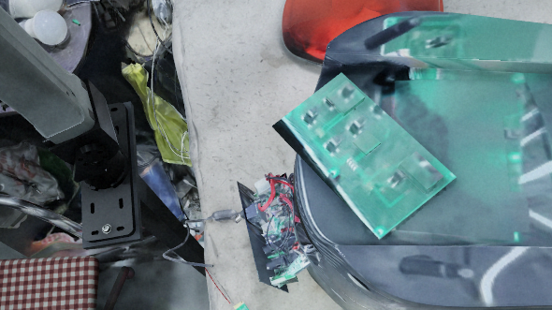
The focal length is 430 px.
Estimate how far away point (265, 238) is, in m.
0.441
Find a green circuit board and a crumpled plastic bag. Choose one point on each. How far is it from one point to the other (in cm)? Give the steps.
Green circuit board: at (359, 160), depth ~ 31.2 cm
Crumpled plastic bag: at (4, 164), depth ~ 112.1 cm
Difference in the image plane ~ 66.9 cm
Depth difference = 112.1 - 31.2 = 80.9 cm
Total distance = sqrt(difference in the image plane**2 + depth difference**2) = sqrt(66.9**2 + 80.9**2) = 105.0 cm
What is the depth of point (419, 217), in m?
0.299
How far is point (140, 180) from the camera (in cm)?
68.6
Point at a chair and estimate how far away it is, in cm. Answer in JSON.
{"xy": [59, 307], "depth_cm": 101.4}
